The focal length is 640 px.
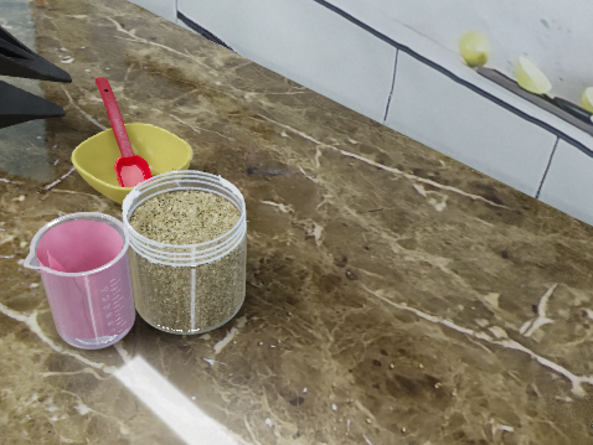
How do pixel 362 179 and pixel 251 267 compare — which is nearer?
pixel 251 267

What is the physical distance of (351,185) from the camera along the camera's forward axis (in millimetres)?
623

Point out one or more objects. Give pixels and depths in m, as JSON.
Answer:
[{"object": "red spoon", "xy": [137, 172], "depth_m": 0.587}, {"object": "round jar", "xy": [184, 208], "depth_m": 0.471}, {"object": "pink measuring cup", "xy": [87, 308], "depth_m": 0.419}]

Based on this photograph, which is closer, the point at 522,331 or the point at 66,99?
the point at 522,331

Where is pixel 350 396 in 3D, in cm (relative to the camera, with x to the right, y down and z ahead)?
(3.8, 11.9, 43.8)

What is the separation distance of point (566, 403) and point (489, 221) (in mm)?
197

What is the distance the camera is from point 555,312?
51.0 cm

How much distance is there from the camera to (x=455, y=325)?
494 millimetres

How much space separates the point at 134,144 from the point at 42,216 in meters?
0.110

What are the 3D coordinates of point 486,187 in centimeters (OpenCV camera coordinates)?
(19.1, -3.5, 63.5)

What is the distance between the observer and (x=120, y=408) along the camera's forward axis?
0.420m

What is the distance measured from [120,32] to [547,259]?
0.600 meters

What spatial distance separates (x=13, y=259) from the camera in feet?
1.694

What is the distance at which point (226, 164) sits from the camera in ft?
2.084

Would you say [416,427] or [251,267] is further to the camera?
[251,267]

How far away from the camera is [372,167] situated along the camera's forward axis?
647 mm

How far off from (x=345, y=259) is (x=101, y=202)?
0.738 feet

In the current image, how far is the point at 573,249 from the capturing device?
0.571 metres
